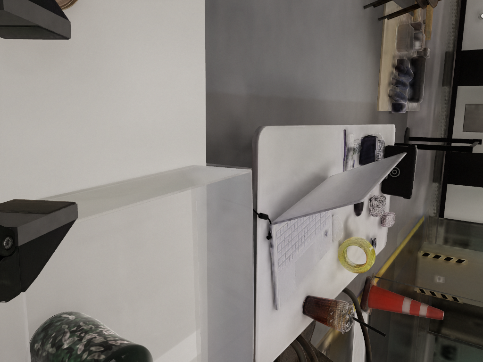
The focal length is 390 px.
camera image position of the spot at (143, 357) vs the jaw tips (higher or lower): lower
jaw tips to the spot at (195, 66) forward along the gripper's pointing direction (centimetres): 32.8
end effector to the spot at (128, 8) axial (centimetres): 23.8
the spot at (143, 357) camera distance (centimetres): 30.2
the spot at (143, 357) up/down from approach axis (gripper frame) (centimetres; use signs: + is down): 18.1
